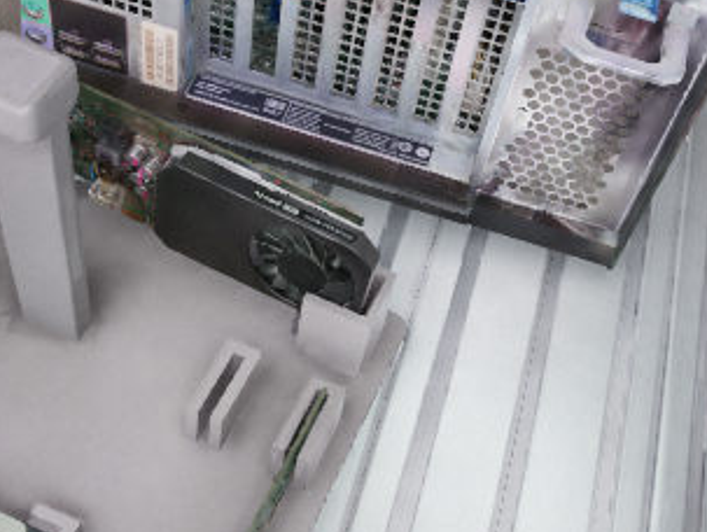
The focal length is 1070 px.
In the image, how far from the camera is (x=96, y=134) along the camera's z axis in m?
0.438

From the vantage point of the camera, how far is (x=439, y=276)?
0.501 metres

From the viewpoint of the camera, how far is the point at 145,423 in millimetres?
431

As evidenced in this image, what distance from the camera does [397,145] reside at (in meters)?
0.520

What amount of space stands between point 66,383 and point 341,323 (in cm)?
11.1

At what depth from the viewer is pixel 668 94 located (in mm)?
436

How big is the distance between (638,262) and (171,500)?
26.4cm

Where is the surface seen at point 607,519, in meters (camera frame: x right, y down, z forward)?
(0.109, 0.108, 0.451)

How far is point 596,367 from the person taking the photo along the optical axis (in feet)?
1.579

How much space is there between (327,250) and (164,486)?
10.8 cm

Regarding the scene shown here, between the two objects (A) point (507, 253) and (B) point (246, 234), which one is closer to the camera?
(B) point (246, 234)

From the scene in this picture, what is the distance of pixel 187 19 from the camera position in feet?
1.606

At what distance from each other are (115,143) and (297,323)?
0.104 metres

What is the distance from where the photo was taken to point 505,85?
1.505 ft

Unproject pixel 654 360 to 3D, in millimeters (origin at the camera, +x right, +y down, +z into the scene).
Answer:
(140, 44, 488)
